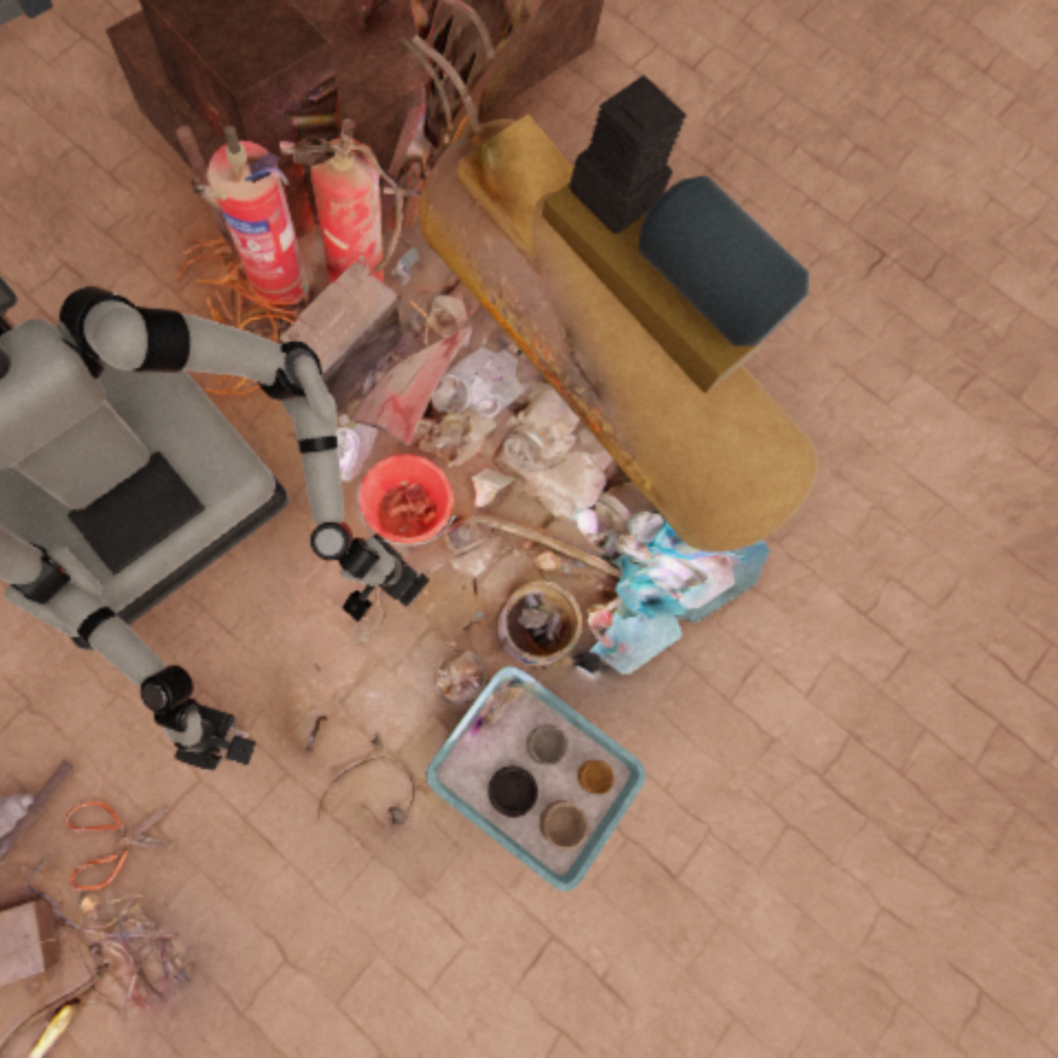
Prompt: 0.5 feet of clearance, enough for the red plastic bucket at (378, 479)? True or false?
Response: False.

Prompt: Tell me the distance between the brown cup at (554, 816) and the yellow gas tank at (609, 256).
Response: 3.3 feet.

Prompt: Could you estimate how far the yellow gas tank is from the camera?
Response: 4.6 feet.

